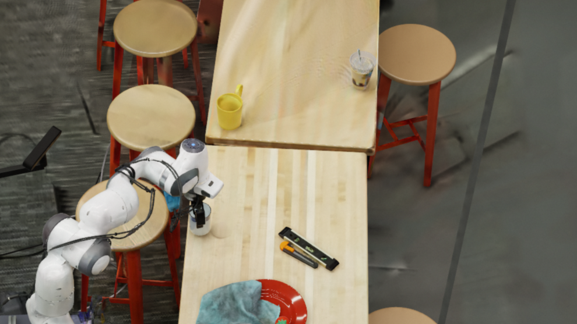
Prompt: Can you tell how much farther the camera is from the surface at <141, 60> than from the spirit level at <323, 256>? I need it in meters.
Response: about 1.58 m

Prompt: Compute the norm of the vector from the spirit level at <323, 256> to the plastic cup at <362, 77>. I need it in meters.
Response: about 0.77 m

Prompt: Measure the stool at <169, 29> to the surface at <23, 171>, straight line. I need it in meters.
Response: about 1.36 m

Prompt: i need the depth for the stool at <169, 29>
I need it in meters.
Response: about 5.70 m

